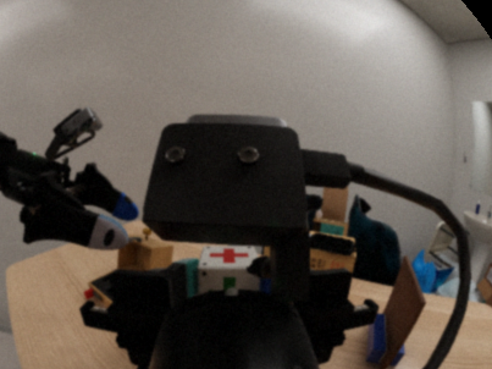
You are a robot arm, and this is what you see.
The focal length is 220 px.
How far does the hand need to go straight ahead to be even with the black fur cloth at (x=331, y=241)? approximately 18.2 cm
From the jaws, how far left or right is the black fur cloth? 19.0 cm right
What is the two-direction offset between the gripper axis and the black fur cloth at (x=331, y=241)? 19.0 cm right and 3.1 cm down
